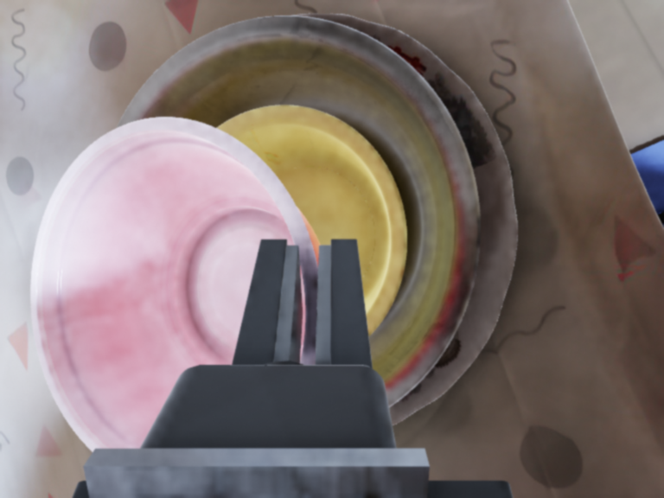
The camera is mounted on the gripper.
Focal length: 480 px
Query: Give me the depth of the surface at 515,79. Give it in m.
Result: about 0.228 metres
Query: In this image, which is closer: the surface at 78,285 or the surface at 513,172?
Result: the surface at 78,285
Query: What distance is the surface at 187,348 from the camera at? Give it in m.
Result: about 0.205 metres
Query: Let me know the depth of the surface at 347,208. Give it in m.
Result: about 0.240 metres
